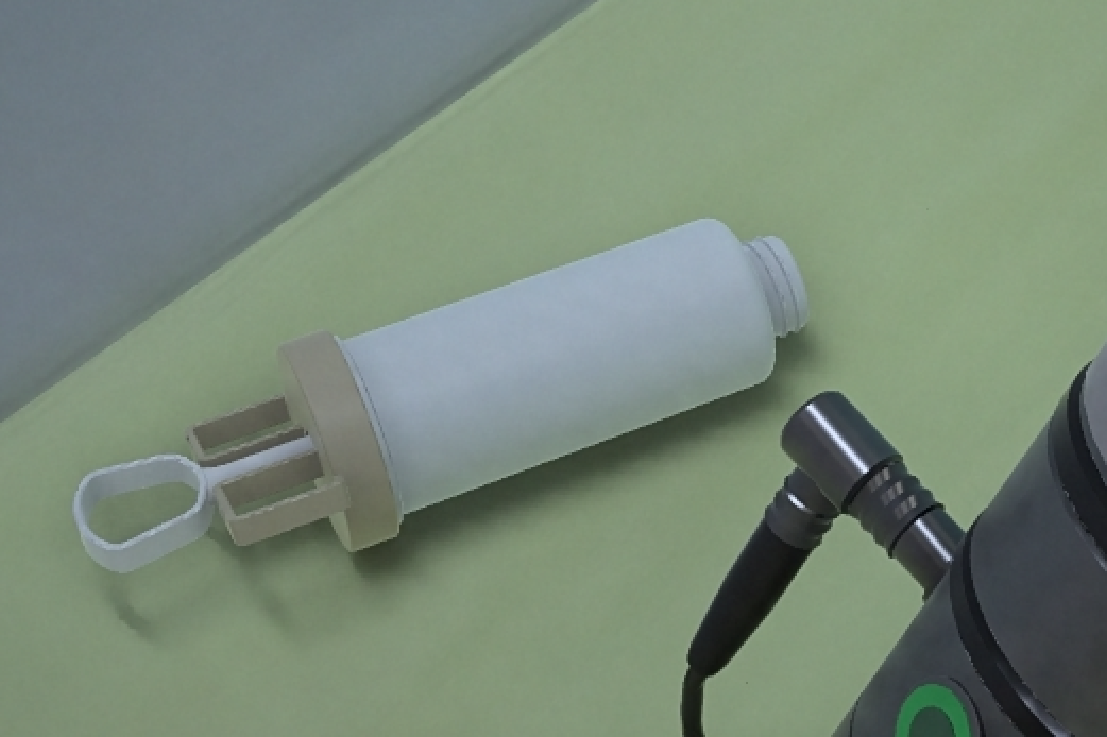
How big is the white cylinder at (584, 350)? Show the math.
Actual size: about 10.9 cm
Endpoints: (373, 426), (800, 274)
Size in pixels = sqrt((800 - 373)^2 + (426 - 274)^2) = 453 px
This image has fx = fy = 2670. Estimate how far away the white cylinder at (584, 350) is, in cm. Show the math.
Depth = focal length * actual size / size in pixels = 2670 * 10.9 / 453 = 64.2 cm
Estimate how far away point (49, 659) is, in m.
0.614
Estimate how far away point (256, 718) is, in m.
0.599
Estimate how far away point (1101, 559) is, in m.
0.294
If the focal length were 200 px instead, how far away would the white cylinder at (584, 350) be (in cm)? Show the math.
Depth = focal length * actual size / size in pixels = 200 * 10.9 / 453 = 4.8 cm
